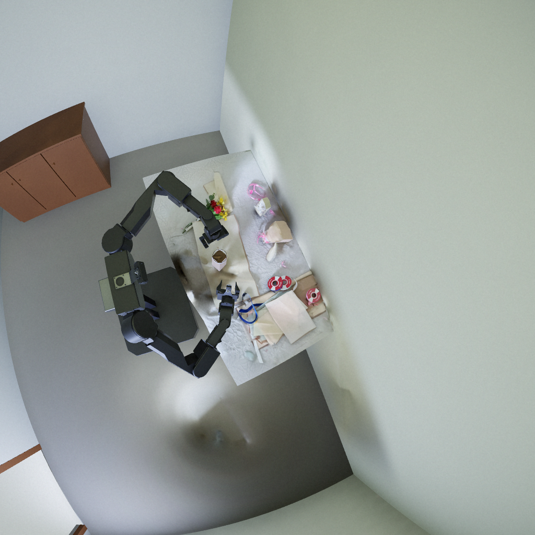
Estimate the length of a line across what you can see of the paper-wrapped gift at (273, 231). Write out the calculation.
Physical size ≈ 18.8 cm
Endpoints: (261, 233), (290, 230)
Size in pixels = sqrt((290 - 261)^2 + (233 - 230)^2) = 29 px
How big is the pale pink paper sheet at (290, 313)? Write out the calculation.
Physical size ≈ 28.9 cm
Endpoints: (279, 296), (305, 334)
Size in pixels = sqrt((305 - 279)^2 + (334 - 296)^2) = 46 px
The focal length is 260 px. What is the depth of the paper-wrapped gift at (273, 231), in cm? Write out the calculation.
Distance = focal length * physical size / size in pixels = 260 * 18.8 / 29 = 168.6 cm
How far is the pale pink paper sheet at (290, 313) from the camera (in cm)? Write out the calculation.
Distance = focal length * physical size / size in pixels = 260 * 28.9 / 46 = 163.3 cm
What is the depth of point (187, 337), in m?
1.929
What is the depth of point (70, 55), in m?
1.107
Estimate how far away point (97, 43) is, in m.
1.147
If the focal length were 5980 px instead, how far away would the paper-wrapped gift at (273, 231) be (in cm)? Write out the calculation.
Distance = focal length * physical size / size in pixels = 5980 * 18.8 / 29 = 3876.7 cm
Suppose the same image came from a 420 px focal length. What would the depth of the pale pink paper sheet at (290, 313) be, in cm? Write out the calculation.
Distance = focal length * physical size / size in pixels = 420 * 28.9 / 46 = 263.9 cm
